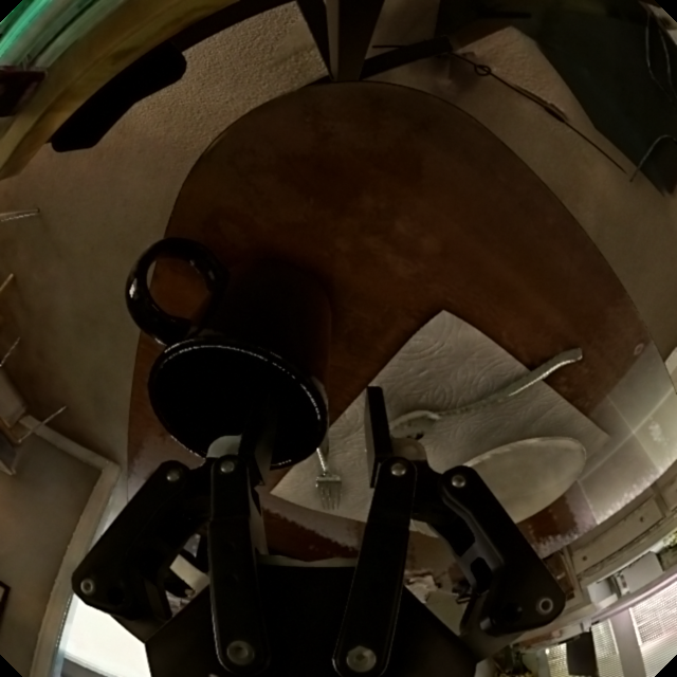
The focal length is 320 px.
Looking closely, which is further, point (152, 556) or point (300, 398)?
point (300, 398)

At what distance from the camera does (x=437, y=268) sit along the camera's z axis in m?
0.192

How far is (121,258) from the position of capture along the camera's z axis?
966 mm

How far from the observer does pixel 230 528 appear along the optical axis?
0.228 feet

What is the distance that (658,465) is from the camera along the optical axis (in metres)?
0.394

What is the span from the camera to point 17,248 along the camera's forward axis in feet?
2.909

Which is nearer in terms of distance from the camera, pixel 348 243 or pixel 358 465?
pixel 348 243

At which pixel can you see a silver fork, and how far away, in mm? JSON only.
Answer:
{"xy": [324, 479], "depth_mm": 312}

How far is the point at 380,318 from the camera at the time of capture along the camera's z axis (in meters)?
0.212

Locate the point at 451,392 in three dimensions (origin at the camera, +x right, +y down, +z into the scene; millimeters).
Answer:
(92, 44, 247)

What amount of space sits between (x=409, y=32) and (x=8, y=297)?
6.818 feet

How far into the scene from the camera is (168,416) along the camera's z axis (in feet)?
0.446

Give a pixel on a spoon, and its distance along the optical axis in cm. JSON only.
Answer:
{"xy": [404, 427], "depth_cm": 26.4}

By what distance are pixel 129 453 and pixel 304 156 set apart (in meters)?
0.369

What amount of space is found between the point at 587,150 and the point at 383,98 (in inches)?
45.85

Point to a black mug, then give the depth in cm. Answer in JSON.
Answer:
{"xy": [274, 314], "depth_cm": 13.1}

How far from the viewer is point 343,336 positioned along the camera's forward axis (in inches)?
8.65

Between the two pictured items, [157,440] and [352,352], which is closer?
[352,352]

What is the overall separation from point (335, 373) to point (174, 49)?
0.833 feet

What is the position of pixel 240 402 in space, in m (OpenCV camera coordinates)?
(-0.059, 0.039, 0.184)
